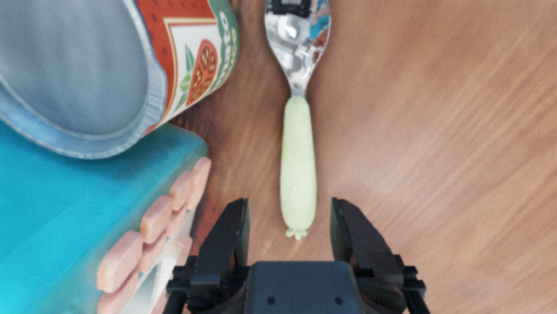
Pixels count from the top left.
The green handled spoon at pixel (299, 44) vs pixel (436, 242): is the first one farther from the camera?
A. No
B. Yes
A
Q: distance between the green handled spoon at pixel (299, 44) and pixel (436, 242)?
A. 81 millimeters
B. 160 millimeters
B
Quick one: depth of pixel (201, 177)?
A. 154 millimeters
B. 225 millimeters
A
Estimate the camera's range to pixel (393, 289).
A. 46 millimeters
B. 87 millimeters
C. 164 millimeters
B
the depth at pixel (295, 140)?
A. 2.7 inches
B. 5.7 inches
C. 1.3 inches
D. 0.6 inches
B
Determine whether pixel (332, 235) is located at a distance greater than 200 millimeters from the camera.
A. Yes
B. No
B
